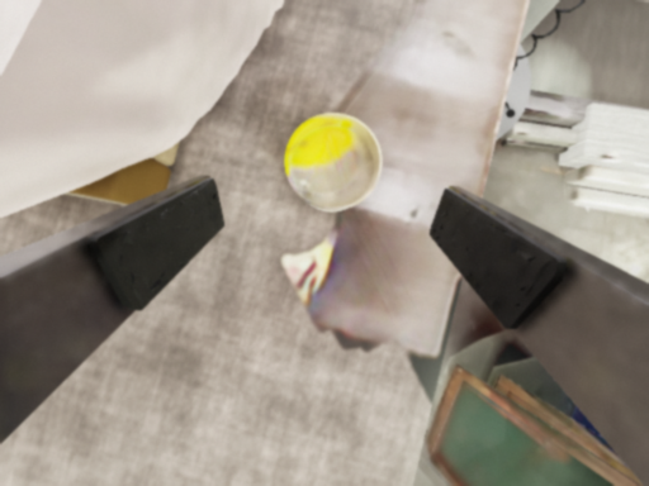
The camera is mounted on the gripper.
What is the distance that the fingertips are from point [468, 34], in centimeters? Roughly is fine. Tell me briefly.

23 centimeters in a straight line.

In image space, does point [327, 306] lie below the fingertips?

Yes.

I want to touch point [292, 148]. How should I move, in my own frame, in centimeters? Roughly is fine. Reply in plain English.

Should be 3 centimeters to the left, 1 centimeter up and 9 centimeters forward.

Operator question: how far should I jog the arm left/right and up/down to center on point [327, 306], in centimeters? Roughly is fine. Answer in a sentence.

0 centimeters to the right and 11 centimeters down should do it.

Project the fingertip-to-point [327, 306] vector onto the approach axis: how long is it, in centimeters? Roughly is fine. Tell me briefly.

4 centimeters or so.

